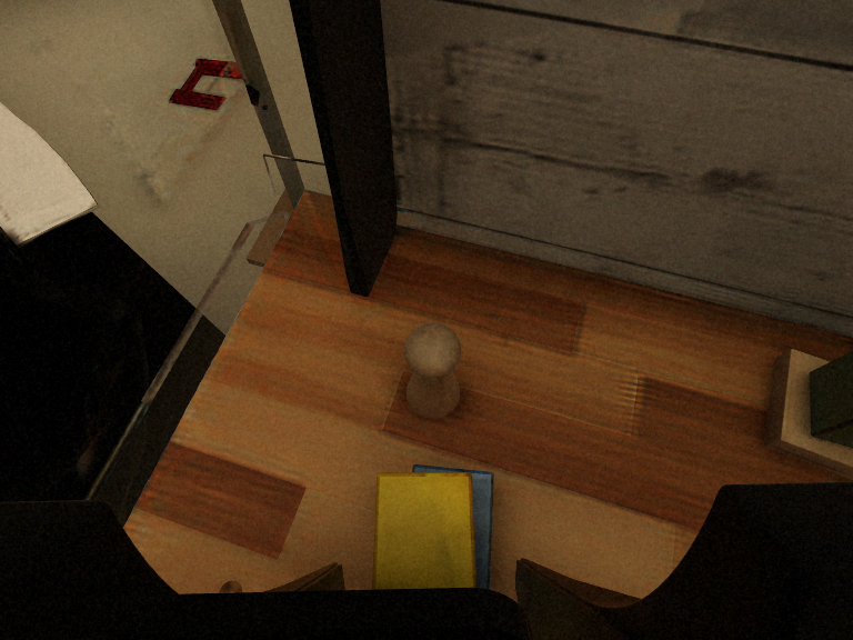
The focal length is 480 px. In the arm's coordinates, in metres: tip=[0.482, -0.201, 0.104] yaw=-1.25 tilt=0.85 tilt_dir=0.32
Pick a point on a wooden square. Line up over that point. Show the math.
Wooden square: pixel (796, 365)
Spot straight below the gripper: (430, 571)
Gap right in the picture ≈ 0.160 m
Gap up in the picture ≈ 0.076 m
Picture right, in the arm's axes = (cos(yaw), sin(yaw)) = (cos(-1.25), sin(-1.25)) = (0.315, -0.949)
Picture up, in the arm's axes = (-sin(yaw), cos(yaw)) = (0.949, 0.315)
Move = gap right × picture right + gap up × picture up = 0.160 × (0.315, -0.949) + 0.076 × (0.949, 0.315) = (0.123, -0.128) m
New position = tip + move = (0.482, -0.201) + (0.123, -0.128) = (0.605, -0.329) m
Distance to move = √(0.123² + (-0.128)²) = 0.178 m
Lined up to begin with (within 0.02 m)? 0.178 ≥ 0.02, so no
